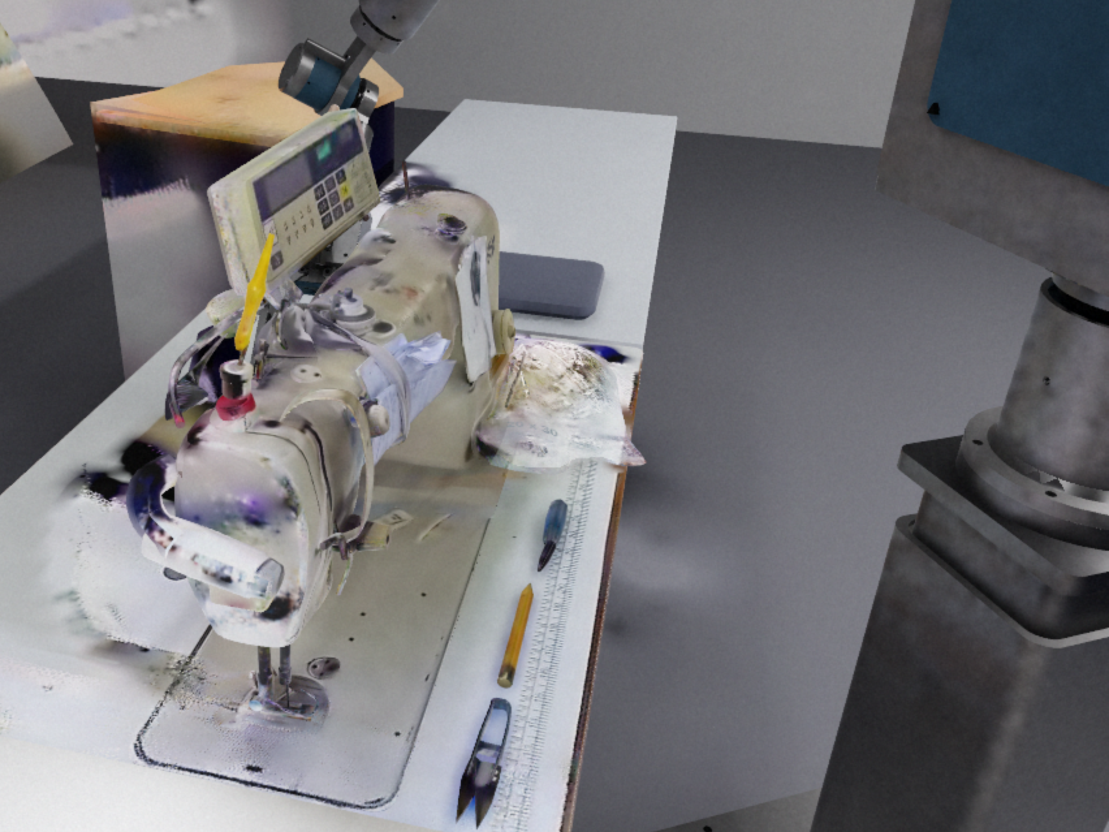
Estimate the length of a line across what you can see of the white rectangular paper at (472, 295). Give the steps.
Actual span ~ 12.1 cm
Opposite edges: (468, 244), (480, 376)
Apparent span = sqrt((480 - 468)**2 + (376 - 244)**2) = 133 px
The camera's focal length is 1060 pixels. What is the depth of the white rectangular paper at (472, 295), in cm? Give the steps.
Distance = focal length * actual span / apparent span = 1060 * 12.1 / 133 = 96.4 cm
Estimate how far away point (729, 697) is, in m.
1.803
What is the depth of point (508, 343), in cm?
101.3
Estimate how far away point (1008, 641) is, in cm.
64.5
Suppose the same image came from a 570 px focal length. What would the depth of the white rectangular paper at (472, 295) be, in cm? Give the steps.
Distance = focal length * actual span / apparent span = 570 * 12.1 / 133 = 51.9 cm
